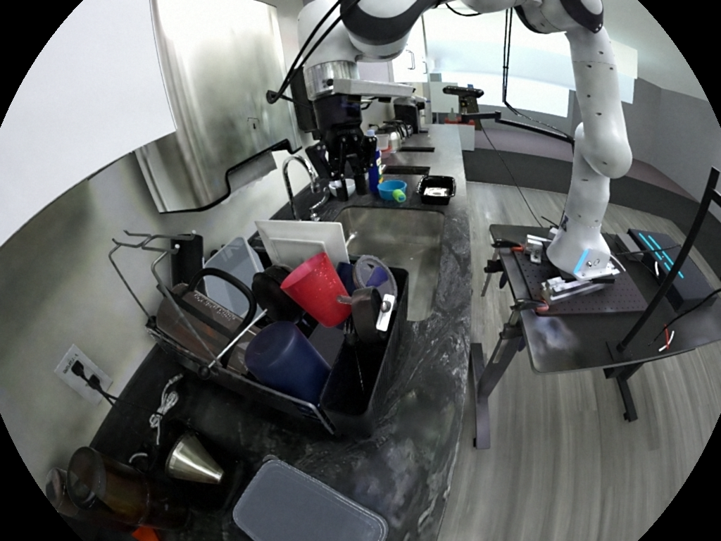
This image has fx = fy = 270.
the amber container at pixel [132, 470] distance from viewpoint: 21.5 centimeters
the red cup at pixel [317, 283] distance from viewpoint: 33.0 centimeters
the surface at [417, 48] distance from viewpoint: 141.8 centimeters
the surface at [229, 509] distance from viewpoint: 27.8 centimeters
